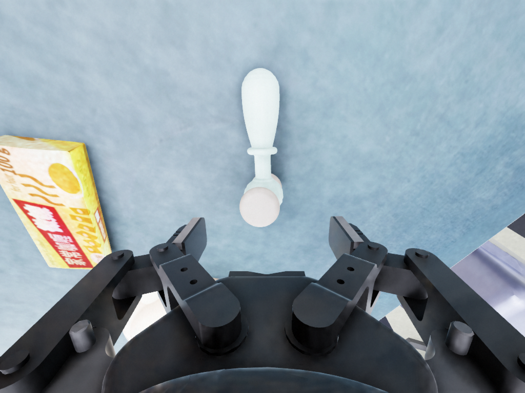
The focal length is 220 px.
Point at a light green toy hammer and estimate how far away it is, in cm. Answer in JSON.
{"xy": [265, 91], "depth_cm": 16.8}
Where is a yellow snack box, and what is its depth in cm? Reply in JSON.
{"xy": [47, 170], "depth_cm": 19.6}
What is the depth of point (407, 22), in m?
0.175
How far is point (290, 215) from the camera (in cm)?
26.7
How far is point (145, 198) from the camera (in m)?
0.245
